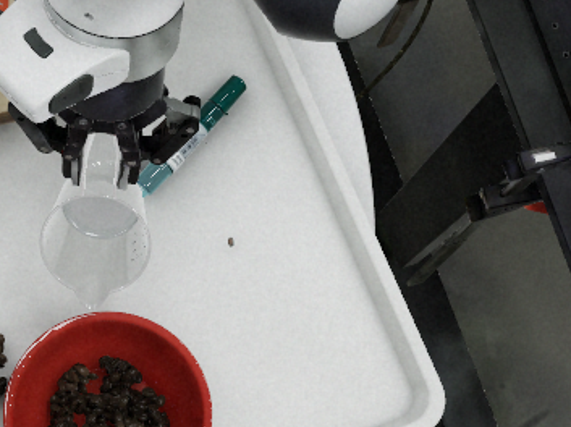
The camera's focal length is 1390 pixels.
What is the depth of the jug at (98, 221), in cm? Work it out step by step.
Physical span ≈ 8.1 cm
Opposite edges: (56, 199), (151, 249)
Apparent span = √((151 - 56)² + (249 - 199)²) = 107 px
Distance = focal length · physical span / apparent span = 1390 · 8.1 / 107 = 105.2 cm
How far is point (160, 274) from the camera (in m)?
1.17
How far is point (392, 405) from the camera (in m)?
1.17
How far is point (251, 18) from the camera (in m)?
1.21
